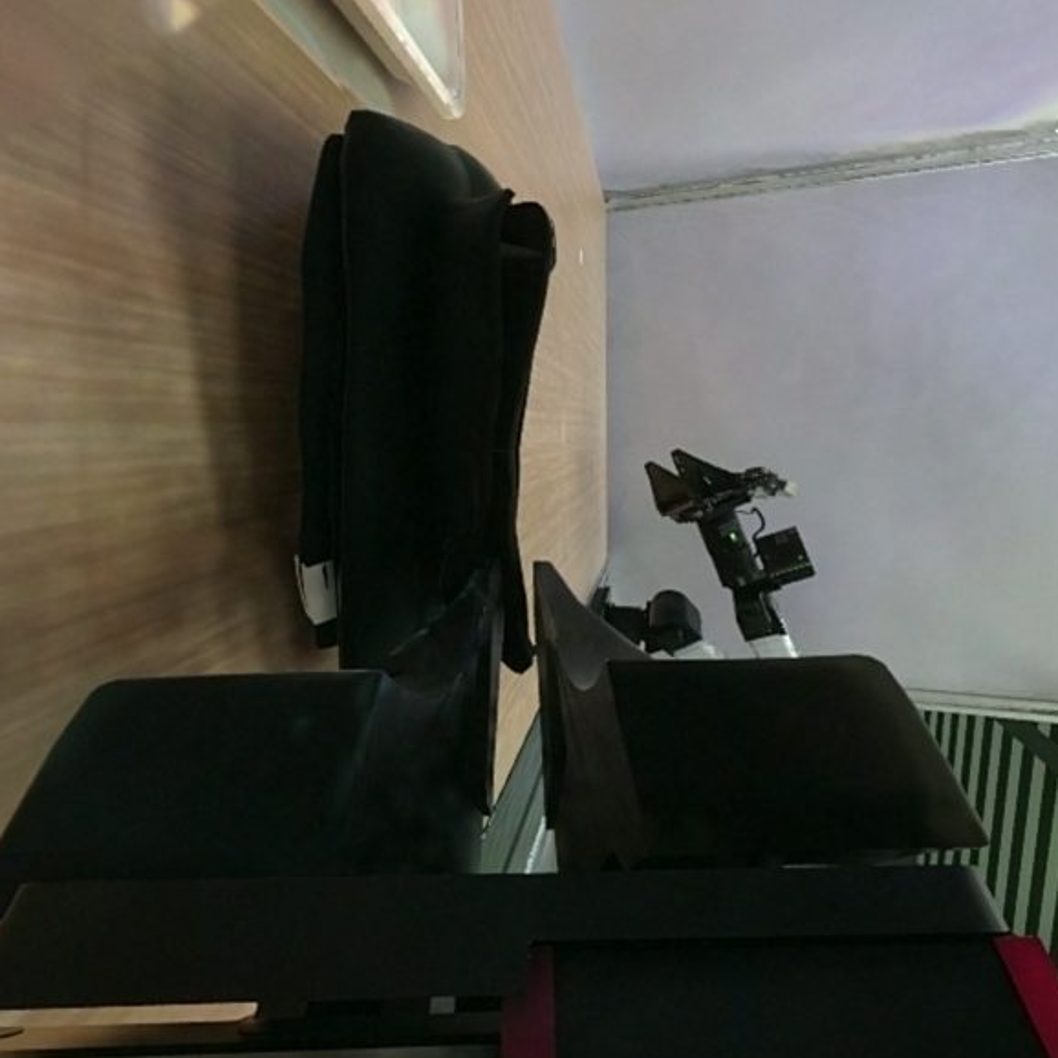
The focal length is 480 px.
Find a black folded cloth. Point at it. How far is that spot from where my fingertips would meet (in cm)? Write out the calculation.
Where the fingertips would meet: at (517, 556), depth: about 14.4 cm
Black folded cloth: at (403, 513), depth: about 14.9 cm
Forward = object depth - fingertip depth = 14.9 - 14.4 = 0.5 cm
Right of the fingertips: about -3.5 cm
Down from the fingertips: about -1.2 cm
Total distance = sqrt(forward^2 + right^2 + down^2) = sqrt(0.5^2 + (-3.5)^2 + (-1.2)^2) = 3.7 cm
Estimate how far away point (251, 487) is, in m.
0.14
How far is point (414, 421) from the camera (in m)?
0.15
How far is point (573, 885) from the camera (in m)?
0.03
